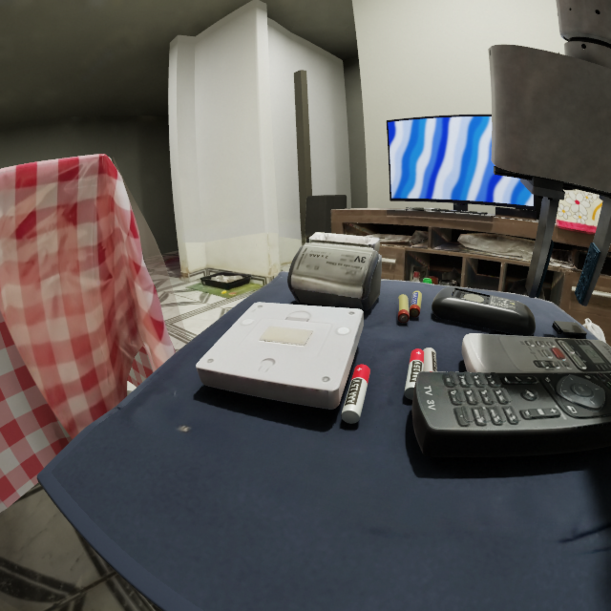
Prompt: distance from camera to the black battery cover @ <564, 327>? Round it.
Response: ~21cm

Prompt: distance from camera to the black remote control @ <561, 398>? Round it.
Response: ~12cm

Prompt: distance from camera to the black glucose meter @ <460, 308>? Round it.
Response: ~24cm

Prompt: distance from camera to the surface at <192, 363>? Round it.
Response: ~21cm

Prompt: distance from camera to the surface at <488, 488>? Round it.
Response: ~10cm

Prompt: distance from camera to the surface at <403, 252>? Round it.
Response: ~144cm

